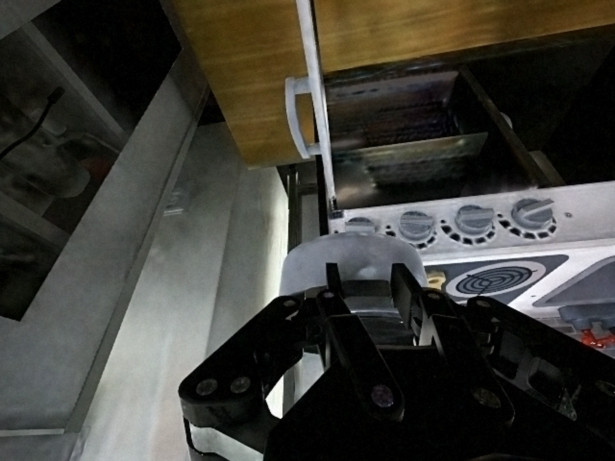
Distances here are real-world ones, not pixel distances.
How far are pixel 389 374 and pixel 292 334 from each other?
5.3cm

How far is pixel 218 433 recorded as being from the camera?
0.07m

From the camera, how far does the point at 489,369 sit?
76mm

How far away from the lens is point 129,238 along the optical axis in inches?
19.61

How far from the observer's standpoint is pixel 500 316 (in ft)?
0.35

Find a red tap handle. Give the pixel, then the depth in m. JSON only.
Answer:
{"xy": [600, 343], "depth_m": 0.425}

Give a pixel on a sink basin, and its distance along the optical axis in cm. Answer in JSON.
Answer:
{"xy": [602, 273], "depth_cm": 45.3}

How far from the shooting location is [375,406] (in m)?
0.07

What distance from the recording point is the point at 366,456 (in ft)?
0.19

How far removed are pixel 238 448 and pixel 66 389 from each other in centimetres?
45.5

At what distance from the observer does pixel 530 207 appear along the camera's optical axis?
326 mm

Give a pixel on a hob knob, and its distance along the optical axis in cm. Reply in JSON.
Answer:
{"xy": [464, 222], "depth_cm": 34.1}

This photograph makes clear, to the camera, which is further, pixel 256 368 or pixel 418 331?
pixel 418 331

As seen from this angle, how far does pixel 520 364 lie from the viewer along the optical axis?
3.95 inches

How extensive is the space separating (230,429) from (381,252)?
13.9 cm

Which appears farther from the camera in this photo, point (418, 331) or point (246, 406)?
point (418, 331)

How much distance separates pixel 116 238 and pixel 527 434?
1.837ft

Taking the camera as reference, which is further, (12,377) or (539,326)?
(12,377)

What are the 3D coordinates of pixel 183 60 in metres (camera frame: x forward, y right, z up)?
(0.750, -0.344, 0.471)

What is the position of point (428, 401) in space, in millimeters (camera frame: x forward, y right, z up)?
(72, 32, -45)
